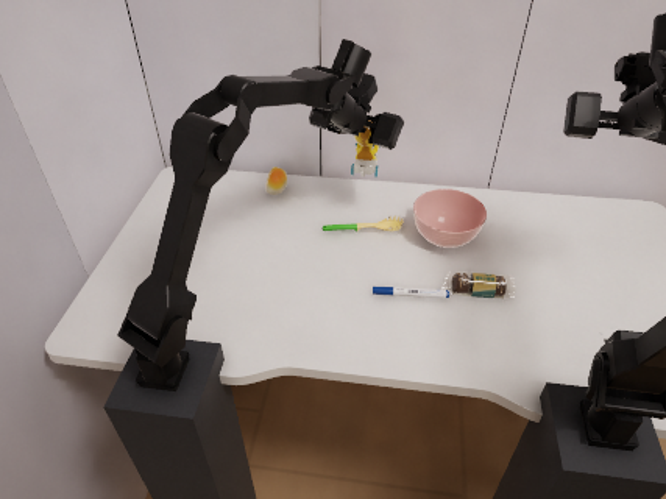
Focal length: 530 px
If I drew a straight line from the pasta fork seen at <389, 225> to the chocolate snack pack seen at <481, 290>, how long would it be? 26cm
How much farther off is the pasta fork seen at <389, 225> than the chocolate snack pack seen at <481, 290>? 17cm
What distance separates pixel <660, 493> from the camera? 73cm
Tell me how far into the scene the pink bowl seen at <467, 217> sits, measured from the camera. 115cm
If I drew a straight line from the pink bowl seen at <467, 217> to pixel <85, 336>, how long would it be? 79cm
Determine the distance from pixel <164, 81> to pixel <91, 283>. 49cm
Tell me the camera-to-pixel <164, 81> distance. 121cm
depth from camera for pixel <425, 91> 114cm
